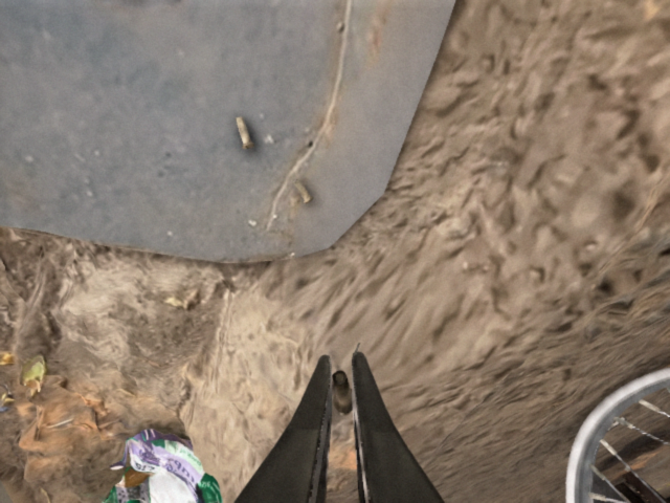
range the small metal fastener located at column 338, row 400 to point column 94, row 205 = 23.6 cm
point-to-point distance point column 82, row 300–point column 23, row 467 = 46.0 cm
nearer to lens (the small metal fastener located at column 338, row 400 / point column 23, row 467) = the small metal fastener located at column 338, row 400
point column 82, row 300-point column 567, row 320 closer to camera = point column 567, row 320
